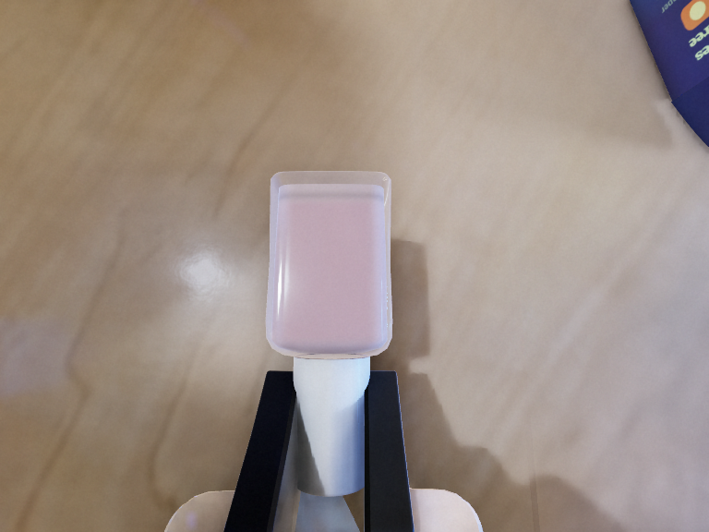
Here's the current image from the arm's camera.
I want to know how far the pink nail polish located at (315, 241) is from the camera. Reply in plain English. The camera's distance to the pink nail polish located at (315, 241) comes out to 3.3in.
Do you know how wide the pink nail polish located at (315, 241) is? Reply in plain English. For the pink nail polish located at (315, 241), the width is 1.0in.
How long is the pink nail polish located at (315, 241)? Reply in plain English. The object referred to as the pink nail polish located at (315, 241) is roughly 1.6in long.
